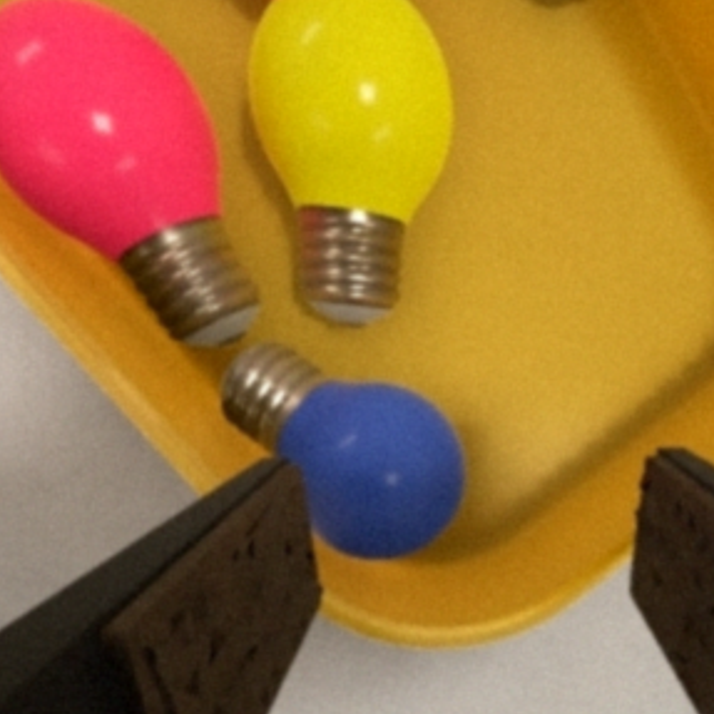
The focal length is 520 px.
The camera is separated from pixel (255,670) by 5.5 centimeters.
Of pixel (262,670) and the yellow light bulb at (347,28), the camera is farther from the yellow light bulb at (347,28).
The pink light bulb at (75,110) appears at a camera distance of 12.4 centimeters.
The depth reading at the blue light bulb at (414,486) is 10.7 centimeters.
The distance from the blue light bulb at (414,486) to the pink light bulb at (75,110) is 8.9 centimeters.
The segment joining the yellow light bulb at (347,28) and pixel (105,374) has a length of 7.6 centimeters.
